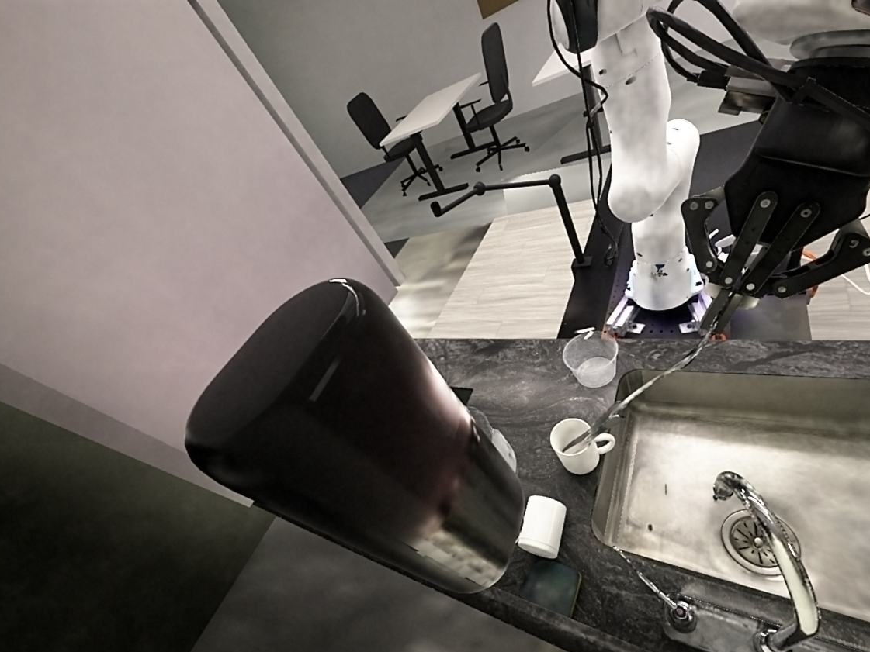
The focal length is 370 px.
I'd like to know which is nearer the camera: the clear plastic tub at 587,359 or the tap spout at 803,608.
the tap spout
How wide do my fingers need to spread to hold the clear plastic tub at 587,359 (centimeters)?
12 centimetres
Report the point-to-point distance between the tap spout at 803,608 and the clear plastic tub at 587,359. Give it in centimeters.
63 centimetres
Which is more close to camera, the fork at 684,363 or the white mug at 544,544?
the fork
